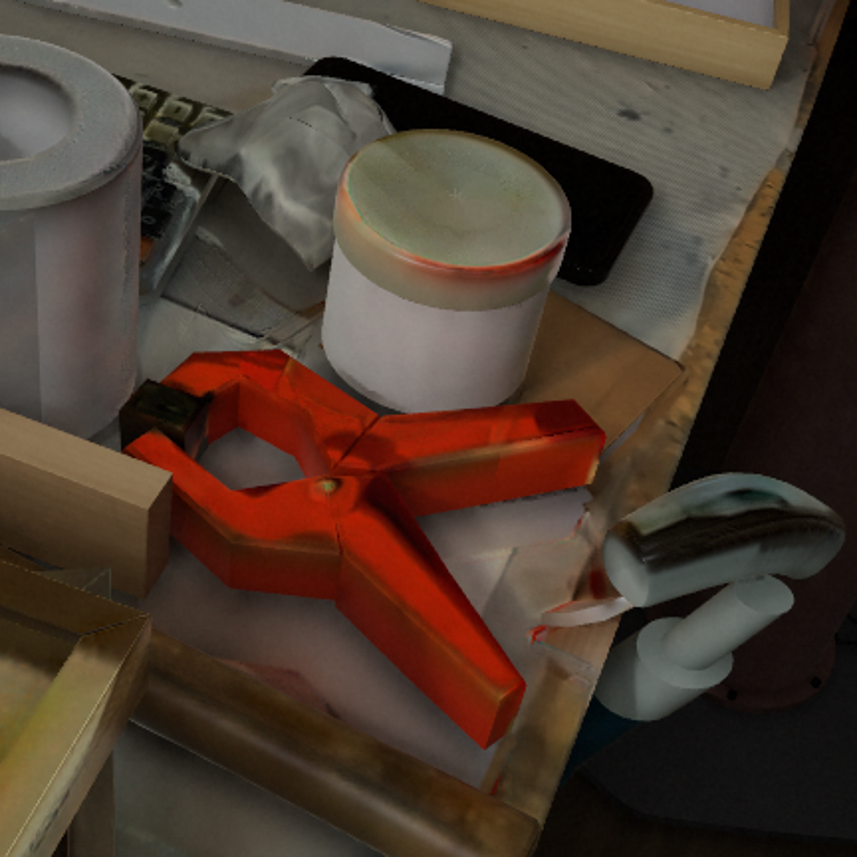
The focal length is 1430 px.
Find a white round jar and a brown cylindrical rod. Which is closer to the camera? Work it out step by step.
White round jar: at (437, 356), depth ≈ 45.3 cm
Brown cylindrical rod: at (189, 691), depth ≈ 36.4 cm
Depths: 36.4 < 45.3
Closer to the camera: brown cylindrical rod
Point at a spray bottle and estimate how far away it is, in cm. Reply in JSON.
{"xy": [768, 526], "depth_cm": 40.8}
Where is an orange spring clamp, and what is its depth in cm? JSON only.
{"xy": [338, 546], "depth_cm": 40.2}
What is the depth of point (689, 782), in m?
1.413
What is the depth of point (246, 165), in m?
0.508
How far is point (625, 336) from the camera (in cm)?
52.4
